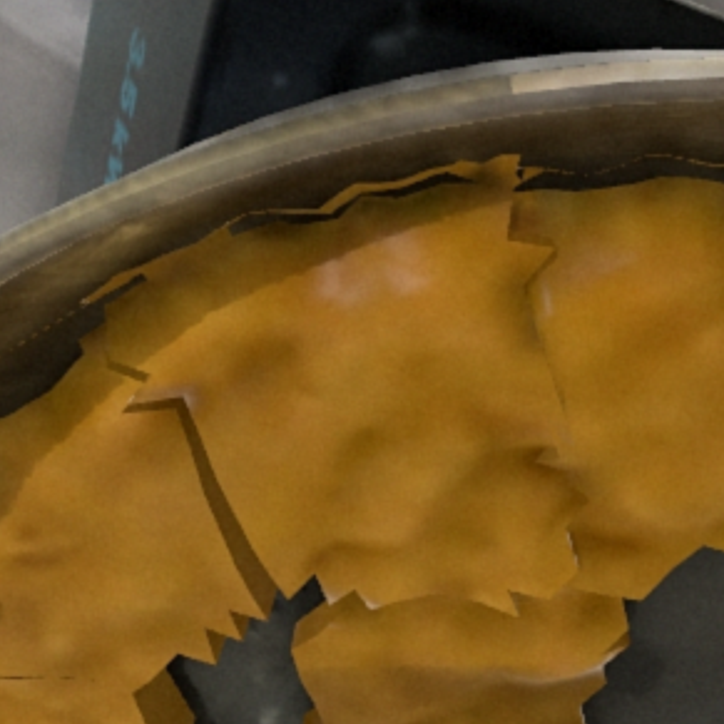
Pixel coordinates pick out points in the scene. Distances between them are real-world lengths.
Point [329, 237] to point [588, 538], how far?
Answer:
approximately 0.063 m
Estimate the true distance between point [620, 192] and point [421, 342].
Answer:
approximately 0.033 m
What's the depth to point [620, 192]?
Answer:
approximately 0.108 m
distance from point [620, 680] to point [558, 376]?
Answer:
approximately 0.074 m
Depth estimate for point [700, 461], please.
Answer:
approximately 0.118 m
Estimate the distance between the camera and point [421, 342].
Answer:
approximately 0.111 m
